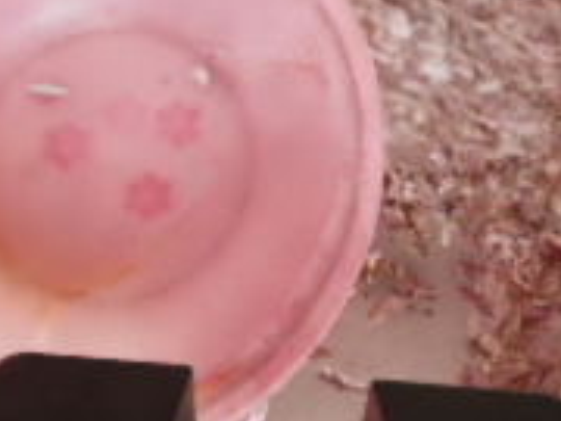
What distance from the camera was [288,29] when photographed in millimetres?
311

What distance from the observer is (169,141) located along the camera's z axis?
40.8cm

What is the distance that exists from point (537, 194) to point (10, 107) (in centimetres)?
43.7

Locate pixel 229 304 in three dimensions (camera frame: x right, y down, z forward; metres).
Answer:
(-0.036, 0.058, 0.345)

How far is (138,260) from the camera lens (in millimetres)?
406

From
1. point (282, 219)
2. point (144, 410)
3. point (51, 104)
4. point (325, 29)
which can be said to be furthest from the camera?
point (51, 104)

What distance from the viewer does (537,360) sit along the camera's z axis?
0.41 m

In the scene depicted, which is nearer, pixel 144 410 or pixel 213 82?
pixel 144 410

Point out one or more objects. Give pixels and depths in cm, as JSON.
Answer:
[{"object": "pink plastic basin", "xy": [260, 176], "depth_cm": 39.7}]

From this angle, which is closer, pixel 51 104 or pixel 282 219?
pixel 282 219

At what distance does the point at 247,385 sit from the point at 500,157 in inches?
10.85

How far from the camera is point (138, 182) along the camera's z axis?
40.6cm

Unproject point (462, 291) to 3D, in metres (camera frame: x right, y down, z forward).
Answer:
(0.140, 0.059, 0.410)

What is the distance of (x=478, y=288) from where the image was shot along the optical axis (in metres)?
0.42

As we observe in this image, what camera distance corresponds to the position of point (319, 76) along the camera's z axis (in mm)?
299

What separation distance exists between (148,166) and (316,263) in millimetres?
187

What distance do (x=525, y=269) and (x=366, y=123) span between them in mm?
218

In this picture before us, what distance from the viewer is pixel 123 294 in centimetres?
40.5
